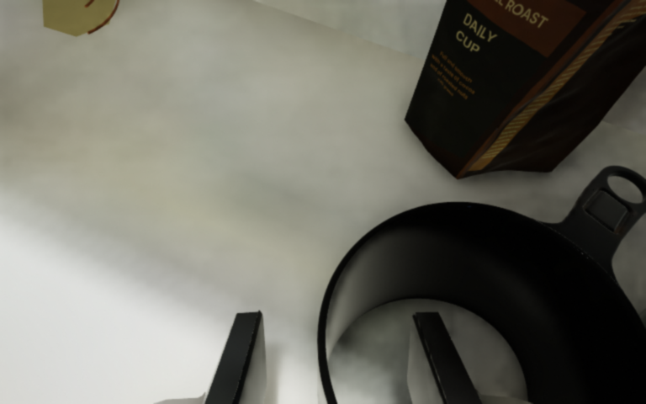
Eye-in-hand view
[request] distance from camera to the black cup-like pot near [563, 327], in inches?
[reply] 5.9 in
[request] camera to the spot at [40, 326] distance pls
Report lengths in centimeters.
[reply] 15.3 cm
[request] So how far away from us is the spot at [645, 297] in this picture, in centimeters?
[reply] 18.8 cm
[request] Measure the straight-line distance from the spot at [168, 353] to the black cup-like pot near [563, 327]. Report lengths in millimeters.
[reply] 134 mm
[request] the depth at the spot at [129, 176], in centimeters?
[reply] 19.8 cm
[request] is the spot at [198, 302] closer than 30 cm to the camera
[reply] Yes
